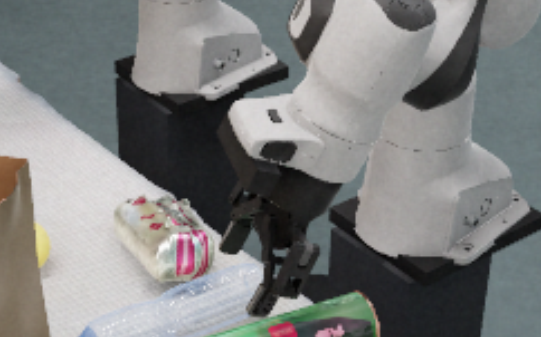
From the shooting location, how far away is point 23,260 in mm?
1192

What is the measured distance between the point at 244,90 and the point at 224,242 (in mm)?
626

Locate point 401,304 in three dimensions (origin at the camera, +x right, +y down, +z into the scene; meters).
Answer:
(0.155, 0.162, 1.505)

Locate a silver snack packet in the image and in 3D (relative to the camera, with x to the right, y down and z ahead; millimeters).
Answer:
[141,219], at (-152, 61, 1484)

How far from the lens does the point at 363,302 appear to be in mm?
1340

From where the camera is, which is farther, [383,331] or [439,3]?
[383,331]

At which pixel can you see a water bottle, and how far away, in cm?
[202, 306], 135.1 cm

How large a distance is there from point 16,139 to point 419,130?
0.606 meters

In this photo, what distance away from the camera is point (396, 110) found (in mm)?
1421

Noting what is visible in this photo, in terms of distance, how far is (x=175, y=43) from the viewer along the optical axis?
70.59 inches

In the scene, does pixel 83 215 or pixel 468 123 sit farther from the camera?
pixel 83 215

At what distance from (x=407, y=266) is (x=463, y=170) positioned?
0.130 meters

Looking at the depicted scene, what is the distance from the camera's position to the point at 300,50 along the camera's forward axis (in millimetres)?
1153

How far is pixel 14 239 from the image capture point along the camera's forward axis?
45.61 inches

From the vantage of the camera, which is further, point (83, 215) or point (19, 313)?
point (83, 215)

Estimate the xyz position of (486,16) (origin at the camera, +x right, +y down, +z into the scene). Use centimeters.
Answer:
(21.7, -15.3, 128.1)

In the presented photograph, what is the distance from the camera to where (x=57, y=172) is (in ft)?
5.455

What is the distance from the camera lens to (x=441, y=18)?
1.187 m

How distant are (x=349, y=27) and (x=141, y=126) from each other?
33.10 inches
